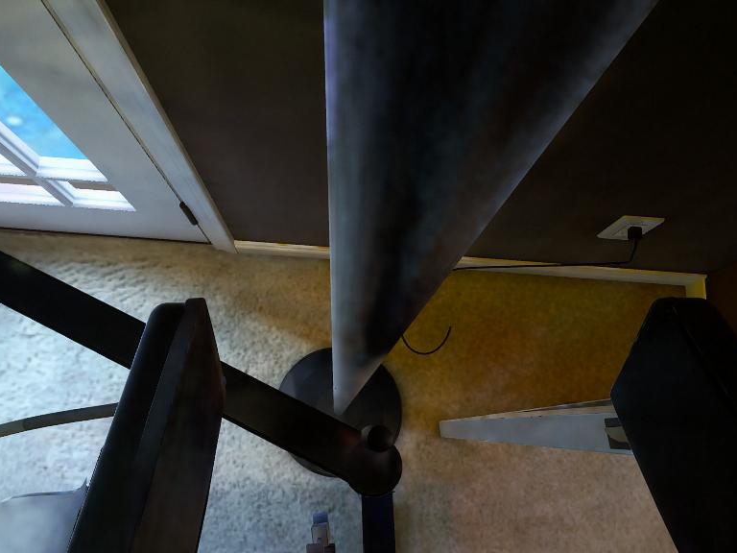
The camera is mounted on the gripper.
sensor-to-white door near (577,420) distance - 58 centimeters
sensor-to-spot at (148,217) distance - 126 centimeters
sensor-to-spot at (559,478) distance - 135 centimeters
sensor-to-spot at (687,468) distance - 7 centimeters
